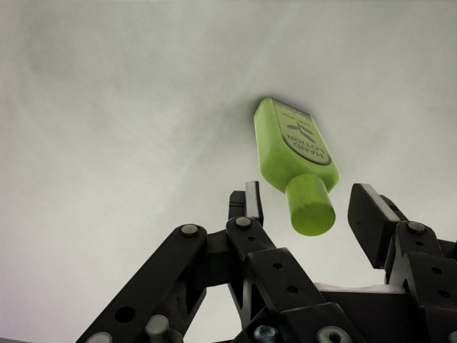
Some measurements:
1. How much should the claw move across and up or down to aim at the green bottle near 293,152?
0.3 cm left; 1.7 cm up
2. What is the projected distance from the fingertips to the green bottle near 293,152 along the approach direction?
around 1.6 cm
3. Does the point at 392,167 lie left or right of the jaws?
right
4. For this image, determine the depth of the point at 383,114.
around 25.0 cm
5. What left-right shift would put the TCP in line with the point at 29,198?
21.3 cm left
6. Before grasping the point at 383,114, what lateral and vertical alignment move is needed?
7.3 cm right; 1.8 cm up
